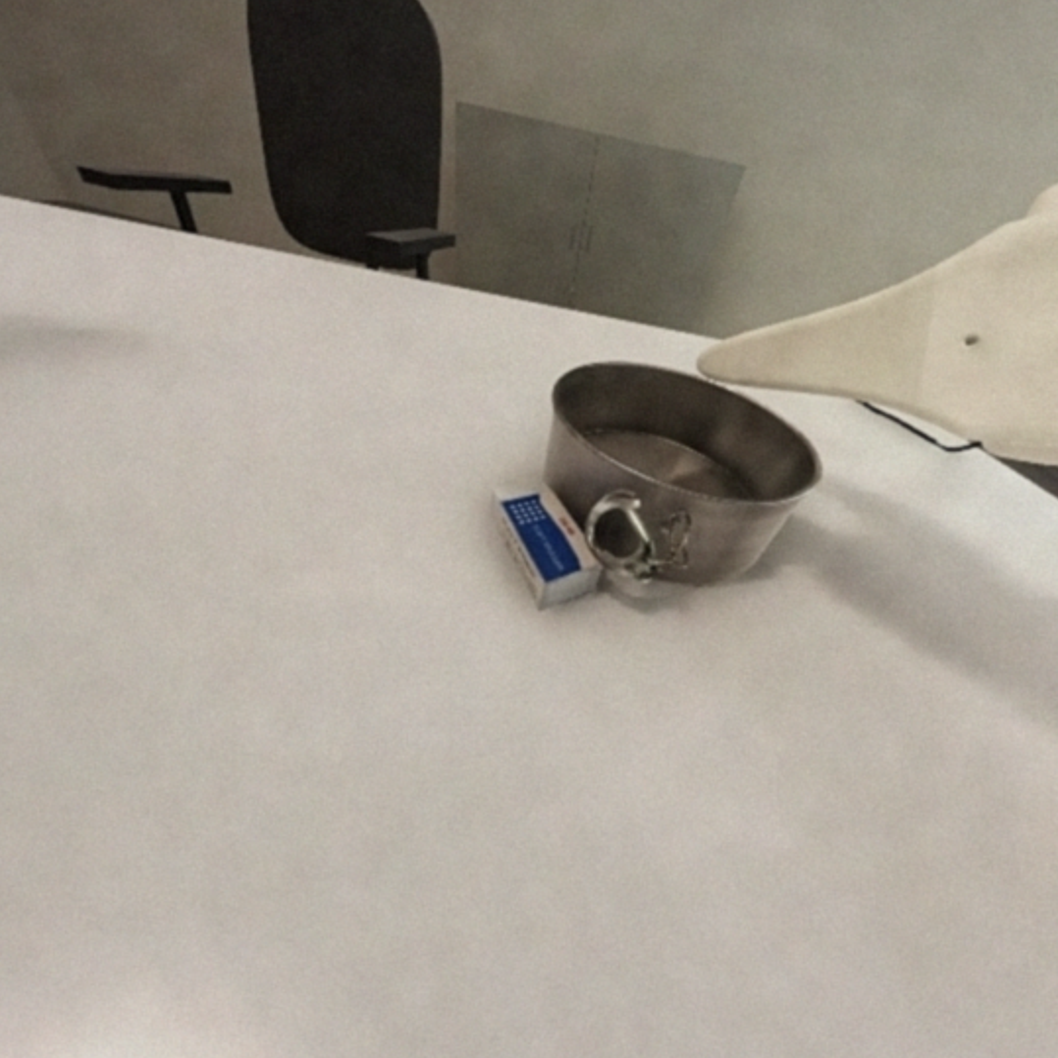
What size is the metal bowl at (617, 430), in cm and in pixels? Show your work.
Real size ≈ 6.8 cm
Edges: (544, 460), (810, 493)
Size in pixels = √((810 − 544)² + (493 − 460)²) = 268 px
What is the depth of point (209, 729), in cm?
6.2
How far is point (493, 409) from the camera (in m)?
0.162
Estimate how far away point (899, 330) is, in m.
0.065
